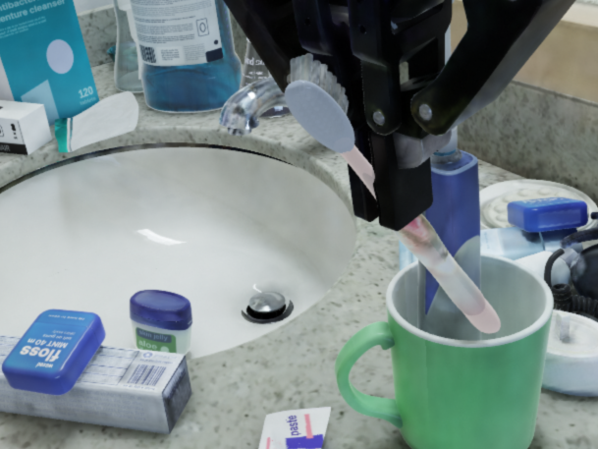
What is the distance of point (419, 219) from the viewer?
279 millimetres

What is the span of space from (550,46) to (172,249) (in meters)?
0.45

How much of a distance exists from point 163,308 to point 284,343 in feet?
0.68

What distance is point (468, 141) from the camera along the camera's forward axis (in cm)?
69.0

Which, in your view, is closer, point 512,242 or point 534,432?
point 534,432

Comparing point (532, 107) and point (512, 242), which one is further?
point (532, 107)

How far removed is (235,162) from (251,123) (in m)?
0.17

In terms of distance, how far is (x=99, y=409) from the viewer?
1.406 ft

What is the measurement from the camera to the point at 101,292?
30.94 inches

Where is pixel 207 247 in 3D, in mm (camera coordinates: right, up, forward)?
(-101, -25, 849)

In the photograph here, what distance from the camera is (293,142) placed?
0.76m

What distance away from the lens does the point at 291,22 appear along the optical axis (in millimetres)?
269

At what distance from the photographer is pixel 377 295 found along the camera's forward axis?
1.710 feet

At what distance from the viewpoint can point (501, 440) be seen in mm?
368

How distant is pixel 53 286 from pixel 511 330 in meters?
0.52

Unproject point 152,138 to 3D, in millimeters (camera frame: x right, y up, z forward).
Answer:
(-159, 94, 835)

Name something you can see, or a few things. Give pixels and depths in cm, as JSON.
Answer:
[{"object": "pink toothbrush", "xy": [310, 88], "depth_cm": 22.0}, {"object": "green mug", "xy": [457, 429], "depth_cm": 36.4}, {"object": "long box", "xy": [111, 387], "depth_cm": 41.9}]
